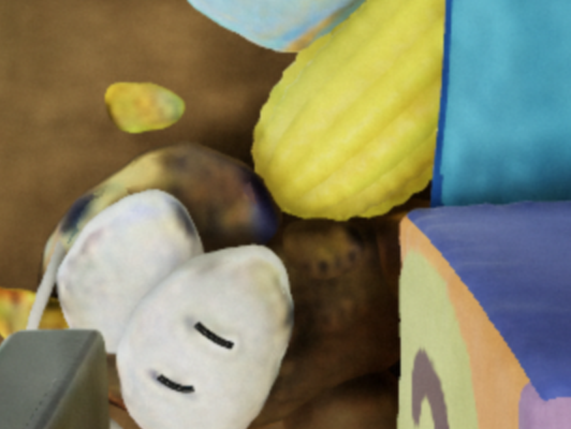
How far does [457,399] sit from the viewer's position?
0.176 metres

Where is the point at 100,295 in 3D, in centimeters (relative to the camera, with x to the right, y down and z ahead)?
(-2.7, 1.2, 21.3)

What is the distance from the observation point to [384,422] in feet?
0.740

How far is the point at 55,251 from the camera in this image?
222 millimetres

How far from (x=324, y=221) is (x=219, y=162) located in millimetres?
19

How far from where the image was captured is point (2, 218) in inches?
9.92

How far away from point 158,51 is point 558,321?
114mm

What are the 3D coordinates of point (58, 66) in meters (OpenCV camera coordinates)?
(-0.040, -0.026, 0.252)

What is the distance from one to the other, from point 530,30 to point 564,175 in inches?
0.90

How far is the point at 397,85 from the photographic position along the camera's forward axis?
0.214 metres

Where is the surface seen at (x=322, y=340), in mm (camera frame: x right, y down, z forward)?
(6, 20, 222)

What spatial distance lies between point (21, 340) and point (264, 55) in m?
0.152

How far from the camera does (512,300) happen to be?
16.8cm

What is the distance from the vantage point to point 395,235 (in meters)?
0.224

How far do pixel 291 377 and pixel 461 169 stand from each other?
4.3cm

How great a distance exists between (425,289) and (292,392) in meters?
0.041

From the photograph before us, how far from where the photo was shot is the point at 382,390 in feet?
0.747

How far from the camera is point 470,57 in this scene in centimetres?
21.0
